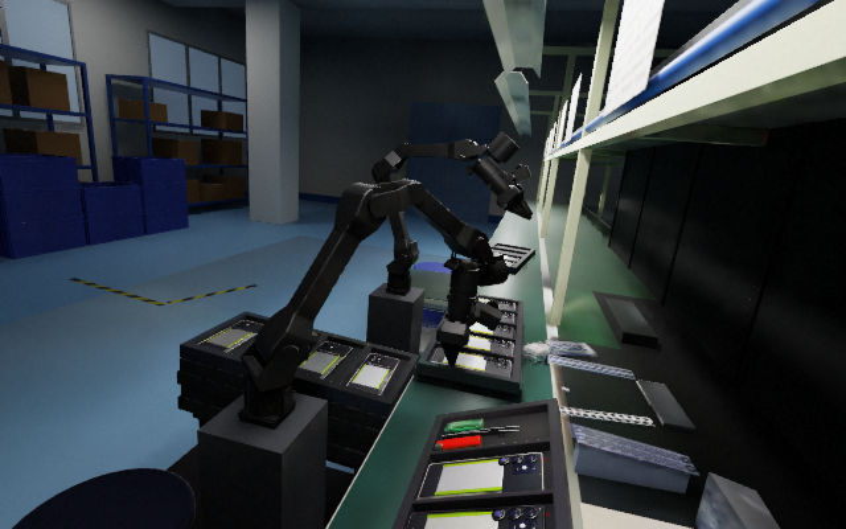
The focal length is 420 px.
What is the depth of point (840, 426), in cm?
67.4
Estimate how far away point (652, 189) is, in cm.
189.9
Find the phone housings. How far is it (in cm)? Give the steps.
Position in the image: (521, 470)
Endpoints: (423, 480), (544, 470)
Size in the image = √((544 − 423)² + (480 − 470)²) = 121 px
Real size ≈ 16.7 cm
Depth = focal length × real size ÷ size in the image = 420 × 16.7 ÷ 121 = 58.0 cm
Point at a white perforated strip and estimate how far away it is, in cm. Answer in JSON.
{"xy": [574, 413], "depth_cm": 81.0}
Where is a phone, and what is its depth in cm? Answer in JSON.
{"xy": [504, 368], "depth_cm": 87.3}
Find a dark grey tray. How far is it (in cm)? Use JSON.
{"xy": [536, 414], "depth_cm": 67.2}
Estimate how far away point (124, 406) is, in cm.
177.0
